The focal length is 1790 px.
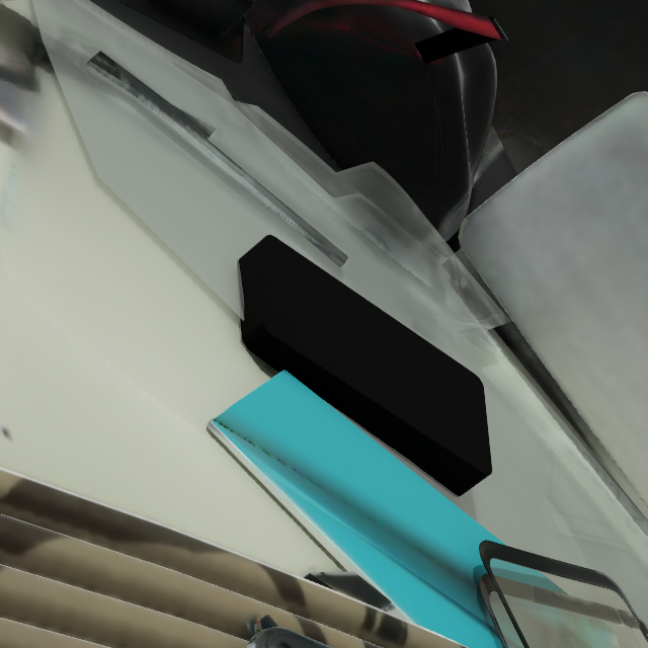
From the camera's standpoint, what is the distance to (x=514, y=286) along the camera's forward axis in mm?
519

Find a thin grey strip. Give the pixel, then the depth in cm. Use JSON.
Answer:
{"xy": [130, 84], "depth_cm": 43.6}

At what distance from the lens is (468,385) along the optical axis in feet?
1.460

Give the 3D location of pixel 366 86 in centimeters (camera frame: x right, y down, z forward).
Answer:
(1.2, -7.0, 52.6)

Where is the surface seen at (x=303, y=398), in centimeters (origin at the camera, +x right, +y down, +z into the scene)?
(-0.5, 1.7, 39.9)

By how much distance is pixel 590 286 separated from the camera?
511mm

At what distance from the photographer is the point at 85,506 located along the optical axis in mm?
307

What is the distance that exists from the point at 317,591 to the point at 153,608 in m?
0.050

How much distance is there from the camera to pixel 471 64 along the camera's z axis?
22.85 inches

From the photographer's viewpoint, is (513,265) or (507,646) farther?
(513,265)

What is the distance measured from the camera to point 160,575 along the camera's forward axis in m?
0.310

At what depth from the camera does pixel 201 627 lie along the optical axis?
311mm

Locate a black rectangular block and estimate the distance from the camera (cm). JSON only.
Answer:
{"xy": [403, 407], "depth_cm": 41.8}

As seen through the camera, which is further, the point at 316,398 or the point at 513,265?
the point at 513,265

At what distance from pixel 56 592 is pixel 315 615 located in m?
0.072

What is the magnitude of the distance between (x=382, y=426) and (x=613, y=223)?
12.5 centimetres

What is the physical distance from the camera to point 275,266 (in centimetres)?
41.5

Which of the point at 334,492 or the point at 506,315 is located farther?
the point at 506,315

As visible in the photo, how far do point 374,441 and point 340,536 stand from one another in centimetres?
4.4
